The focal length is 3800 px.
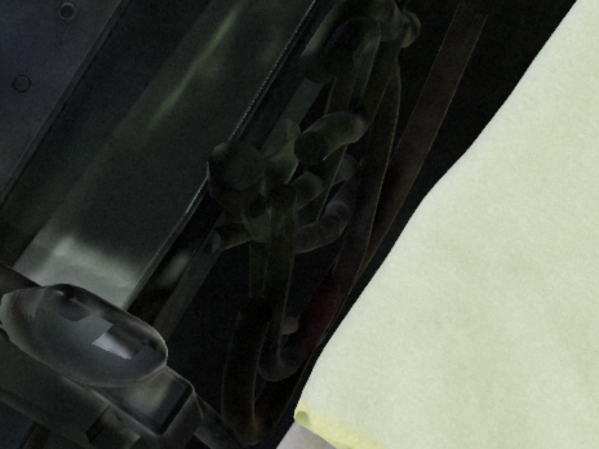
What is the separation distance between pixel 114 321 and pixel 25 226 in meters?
0.101

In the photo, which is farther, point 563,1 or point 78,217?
point 563,1

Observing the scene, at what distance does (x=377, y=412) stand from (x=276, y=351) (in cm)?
15.5

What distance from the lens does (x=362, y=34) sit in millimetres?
1046

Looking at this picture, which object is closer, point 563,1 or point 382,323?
point 382,323

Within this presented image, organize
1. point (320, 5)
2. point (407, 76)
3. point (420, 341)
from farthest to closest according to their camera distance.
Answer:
point (407, 76)
point (320, 5)
point (420, 341)

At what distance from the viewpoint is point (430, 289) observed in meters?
1.020

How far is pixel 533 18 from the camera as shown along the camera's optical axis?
186.9cm

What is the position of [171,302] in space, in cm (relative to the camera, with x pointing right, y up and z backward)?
(-3.6, -2.2, -106.9)

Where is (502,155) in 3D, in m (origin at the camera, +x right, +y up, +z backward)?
(0.055, 0.019, -1.027)

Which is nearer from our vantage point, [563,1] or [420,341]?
[420,341]

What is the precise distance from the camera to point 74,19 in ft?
3.559

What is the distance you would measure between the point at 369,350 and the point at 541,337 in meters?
0.047

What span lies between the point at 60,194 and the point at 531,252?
0.139 meters

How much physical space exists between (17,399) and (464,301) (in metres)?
0.127

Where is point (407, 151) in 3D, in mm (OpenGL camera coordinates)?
(34, 23, -1214)

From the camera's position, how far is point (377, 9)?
1066 mm

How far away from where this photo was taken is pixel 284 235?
3.585 ft

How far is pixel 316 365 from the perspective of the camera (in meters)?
1.020

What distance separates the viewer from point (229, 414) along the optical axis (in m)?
1.150

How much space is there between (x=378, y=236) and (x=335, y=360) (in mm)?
202

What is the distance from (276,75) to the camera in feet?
3.542

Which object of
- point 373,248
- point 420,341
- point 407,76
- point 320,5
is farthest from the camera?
point 407,76
